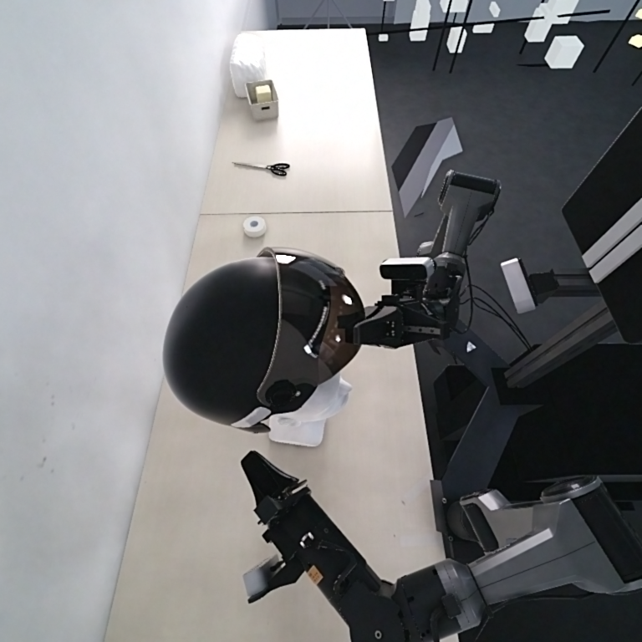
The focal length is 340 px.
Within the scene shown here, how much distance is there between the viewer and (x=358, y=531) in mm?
737

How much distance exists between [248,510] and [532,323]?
174.0 cm

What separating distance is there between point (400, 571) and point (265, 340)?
646 millimetres

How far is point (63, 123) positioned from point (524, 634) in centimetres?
198.3

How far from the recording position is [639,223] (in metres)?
0.406

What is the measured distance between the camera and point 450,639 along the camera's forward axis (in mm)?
649

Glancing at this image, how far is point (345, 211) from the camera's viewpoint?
1203mm

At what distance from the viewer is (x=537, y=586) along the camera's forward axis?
33.1cm

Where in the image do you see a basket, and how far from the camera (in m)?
[257,109], 1.422 m

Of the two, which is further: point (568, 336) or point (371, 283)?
point (371, 283)

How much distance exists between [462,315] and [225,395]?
1732mm

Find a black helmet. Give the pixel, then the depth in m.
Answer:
(274, 317), 0.365 m

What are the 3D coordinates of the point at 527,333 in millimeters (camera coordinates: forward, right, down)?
(1800, 1100, 65)

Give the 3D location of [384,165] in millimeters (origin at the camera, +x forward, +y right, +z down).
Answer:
(1322, 248, -612)

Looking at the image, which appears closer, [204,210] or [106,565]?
[106,565]

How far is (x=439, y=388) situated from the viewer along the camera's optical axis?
4.951 ft

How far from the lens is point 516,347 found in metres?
1.761

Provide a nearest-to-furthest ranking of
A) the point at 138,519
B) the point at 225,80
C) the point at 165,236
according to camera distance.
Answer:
the point at 138,519 → the point at 165,236 → the point at 225,80

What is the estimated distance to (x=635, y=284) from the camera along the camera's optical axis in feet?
1.352
